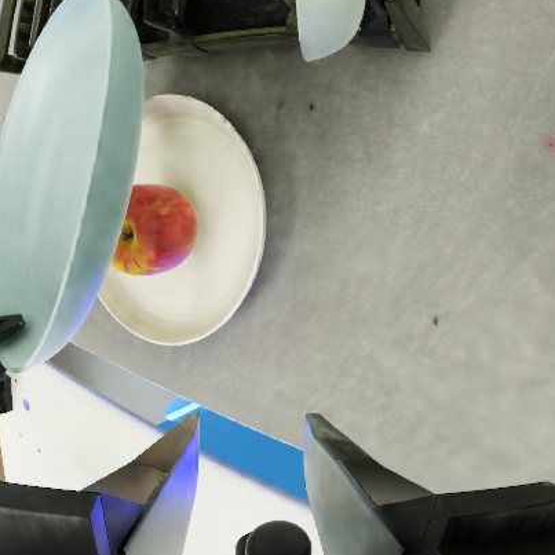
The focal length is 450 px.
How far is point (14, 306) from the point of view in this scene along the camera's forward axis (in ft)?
0.789

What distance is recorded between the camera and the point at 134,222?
0.297m

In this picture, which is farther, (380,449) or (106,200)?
(380,449)

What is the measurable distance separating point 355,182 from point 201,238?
0.424 feet

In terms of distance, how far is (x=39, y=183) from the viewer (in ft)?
0.813

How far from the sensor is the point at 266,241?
327 mm

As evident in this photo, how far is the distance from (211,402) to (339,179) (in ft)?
0.695

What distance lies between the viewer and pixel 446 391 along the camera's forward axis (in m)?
0.276

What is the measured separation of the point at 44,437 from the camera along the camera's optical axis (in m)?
0.523

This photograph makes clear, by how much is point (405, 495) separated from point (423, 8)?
0.903 feet

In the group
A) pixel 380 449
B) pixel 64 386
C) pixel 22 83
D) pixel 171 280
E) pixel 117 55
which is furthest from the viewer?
pixel 64 386

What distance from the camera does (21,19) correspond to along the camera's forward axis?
1.099 feet

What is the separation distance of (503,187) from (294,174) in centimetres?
14.0

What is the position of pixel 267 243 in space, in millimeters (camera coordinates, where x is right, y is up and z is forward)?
(-7, 25, 327)

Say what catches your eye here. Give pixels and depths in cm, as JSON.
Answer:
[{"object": "blue plate", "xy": [91, 73], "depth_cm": 20.5}, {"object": "green plate", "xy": [332, 22], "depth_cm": 16.2}]

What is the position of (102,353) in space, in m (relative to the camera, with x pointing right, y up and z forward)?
(-0.179, -0.077, 0.438)

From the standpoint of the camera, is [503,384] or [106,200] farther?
[503,384]

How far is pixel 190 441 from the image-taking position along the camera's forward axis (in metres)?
0.107
